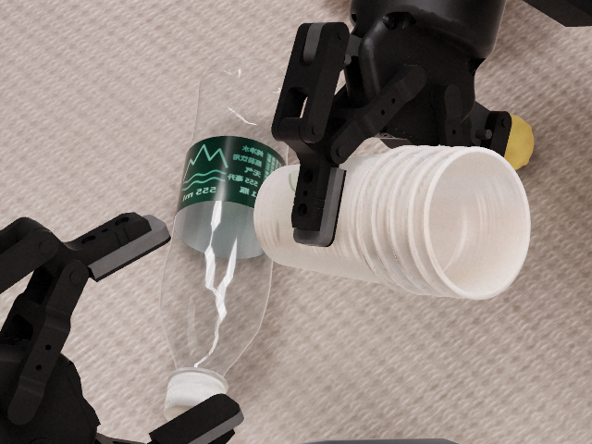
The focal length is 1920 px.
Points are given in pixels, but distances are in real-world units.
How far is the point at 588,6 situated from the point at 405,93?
0.097 m

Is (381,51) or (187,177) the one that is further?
(187,177)

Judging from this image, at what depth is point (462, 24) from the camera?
0.928 meters

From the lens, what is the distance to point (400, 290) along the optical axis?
919 millimetres

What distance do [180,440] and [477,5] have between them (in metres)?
0.266

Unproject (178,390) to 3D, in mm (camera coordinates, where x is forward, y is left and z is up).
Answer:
(1035, 63, -91)

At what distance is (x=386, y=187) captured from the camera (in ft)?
2.940

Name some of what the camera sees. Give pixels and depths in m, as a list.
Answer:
- white cup (478, 185): 0.928 m

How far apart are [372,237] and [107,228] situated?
0.154 metres

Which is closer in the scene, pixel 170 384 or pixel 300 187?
pixel 300 187

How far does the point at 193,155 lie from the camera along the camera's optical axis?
1106 millimetres

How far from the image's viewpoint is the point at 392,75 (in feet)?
3.059

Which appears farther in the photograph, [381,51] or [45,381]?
[381,51]

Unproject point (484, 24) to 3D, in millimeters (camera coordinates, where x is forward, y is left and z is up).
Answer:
(936, -92, 96)

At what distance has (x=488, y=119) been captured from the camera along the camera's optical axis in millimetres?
988

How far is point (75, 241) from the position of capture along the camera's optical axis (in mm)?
788

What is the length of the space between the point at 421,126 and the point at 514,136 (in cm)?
19.4

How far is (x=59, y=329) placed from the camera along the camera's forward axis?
0.771 m
